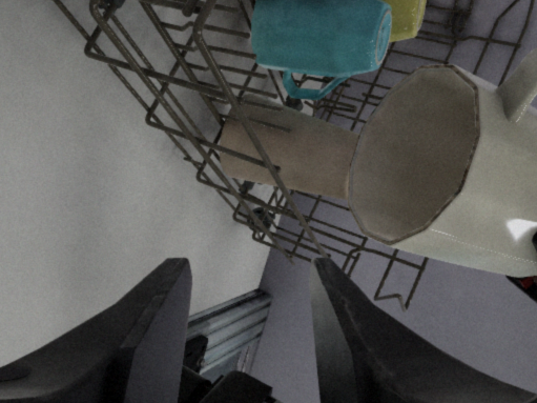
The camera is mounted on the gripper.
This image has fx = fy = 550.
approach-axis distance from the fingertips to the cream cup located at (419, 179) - 12 centimetres
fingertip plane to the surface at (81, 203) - 22 centimetres
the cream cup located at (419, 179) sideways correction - Right by 9 centimetres
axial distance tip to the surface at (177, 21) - 37 centimetres
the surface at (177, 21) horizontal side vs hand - Left
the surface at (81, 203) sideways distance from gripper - Left by 15 centimetres
